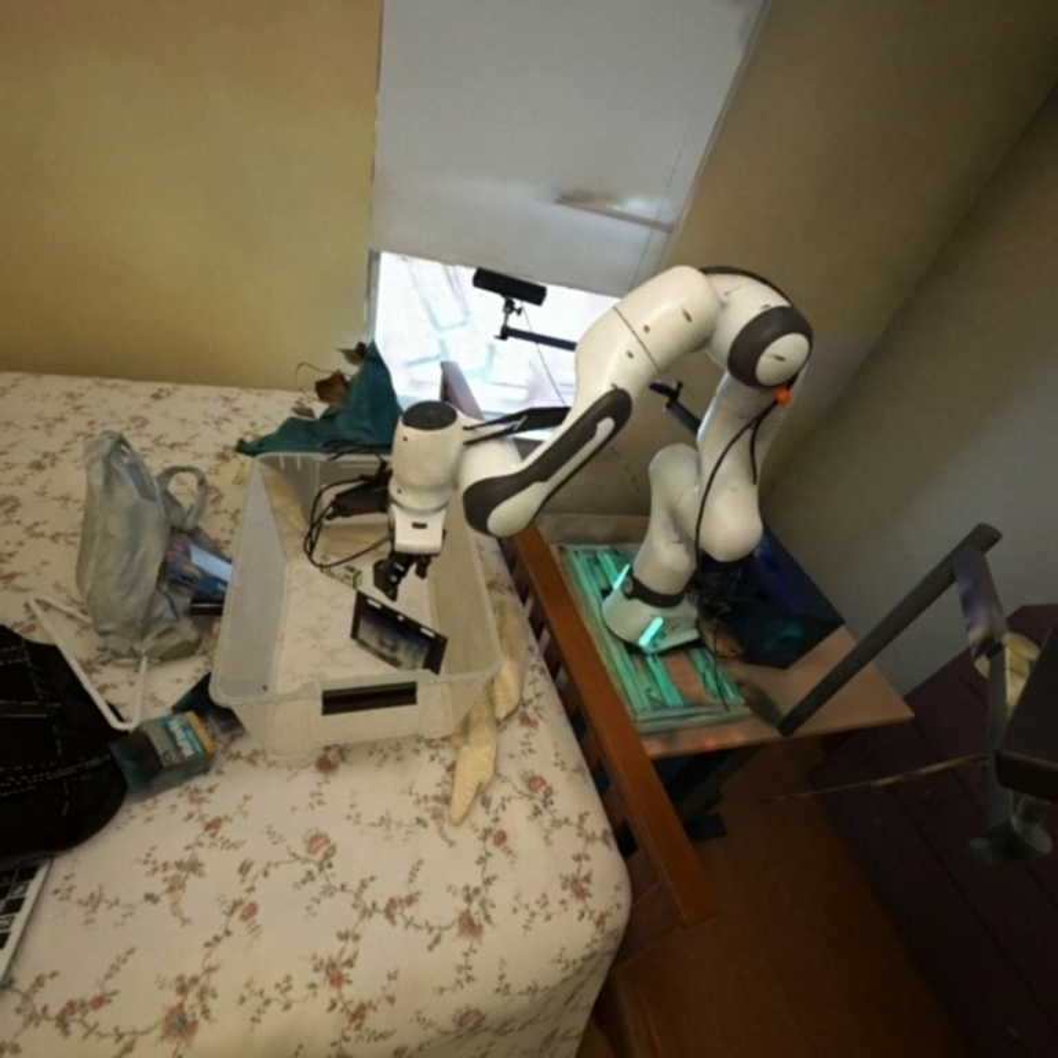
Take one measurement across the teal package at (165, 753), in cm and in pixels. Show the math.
Real span ≈ 9.8 cm
Edge pixels: (154, 719), (174, 782)
Span in the image = √((174 − 154)² + (782 − 719)²) = 66 px
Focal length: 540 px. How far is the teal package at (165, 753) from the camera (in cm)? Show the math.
Depth = focal length × real span / span in the image = 540 × 9.8 / 66 = 80.2 cm
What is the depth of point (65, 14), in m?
1.13
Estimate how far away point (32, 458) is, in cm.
125.1
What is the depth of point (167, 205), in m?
1.39
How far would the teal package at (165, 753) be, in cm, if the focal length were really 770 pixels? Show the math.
Depth = focal length × real span / span in the image = 770 × 9.8 / 66 = 114.3 cm
